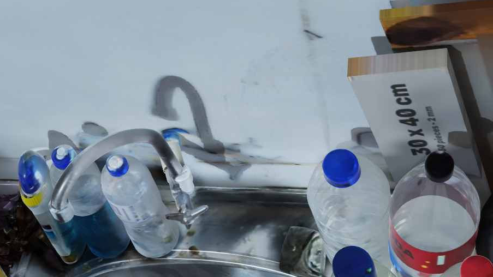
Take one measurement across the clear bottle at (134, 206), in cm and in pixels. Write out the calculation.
Physical span ≈ 6.1 cm
Edge pixels: (117, 215), (160, 194)
Span in pixels = √((160 − 117)² + (215 − 194)²) = 48 px
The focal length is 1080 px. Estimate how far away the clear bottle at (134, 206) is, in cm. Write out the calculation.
Distance from the camera = focal length × physical span ÷ span in pixels = 1080 × 6.1 ÷ 48 = 137.2 cm
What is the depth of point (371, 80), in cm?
108.8
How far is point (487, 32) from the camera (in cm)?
105.9
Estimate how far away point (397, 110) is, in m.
1.14
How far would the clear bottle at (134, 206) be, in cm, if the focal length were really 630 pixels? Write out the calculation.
Distance from the camera = focal length × physical span ÷ span in pixels = 630 × 6.1 ÷ 48 = 80.1 cm
